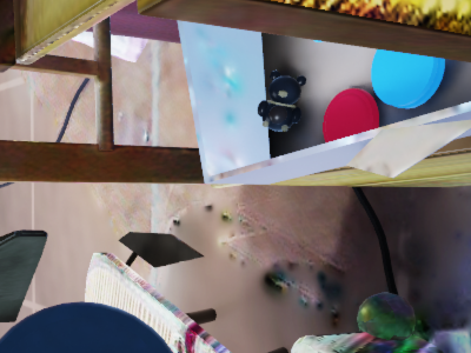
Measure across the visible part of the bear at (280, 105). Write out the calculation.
True size ≈ 3.8 cm
Edges: (275, 130), (287, 76)
Size in the image = √((287 − 275)² + (130 − 76)²) = 55 px
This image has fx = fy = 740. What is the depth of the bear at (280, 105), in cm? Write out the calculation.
Distance = focal length × true size ÷ size in the image = 740 × 3.8 ÷ 55 = 51.1 cm
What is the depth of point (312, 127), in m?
0.525
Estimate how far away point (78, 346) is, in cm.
15.2
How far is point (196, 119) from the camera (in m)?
0.537
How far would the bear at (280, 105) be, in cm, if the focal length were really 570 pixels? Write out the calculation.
Distance = focal length × true size ÷ size in the image = 570 × 3.8 ÷ 55 = 39.4 cm
